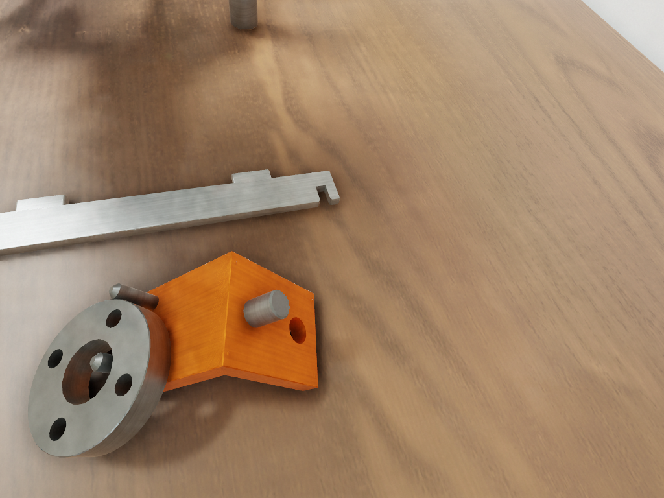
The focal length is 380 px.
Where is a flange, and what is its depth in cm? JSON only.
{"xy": [113, 425], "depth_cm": 11.2}
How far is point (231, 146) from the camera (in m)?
0.215
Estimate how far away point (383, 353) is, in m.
0.163
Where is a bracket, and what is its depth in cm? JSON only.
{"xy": [232, 297], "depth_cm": 12.5}
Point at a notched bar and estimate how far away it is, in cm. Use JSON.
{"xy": [241, 200], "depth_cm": 18.9}
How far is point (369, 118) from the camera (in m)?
0.244
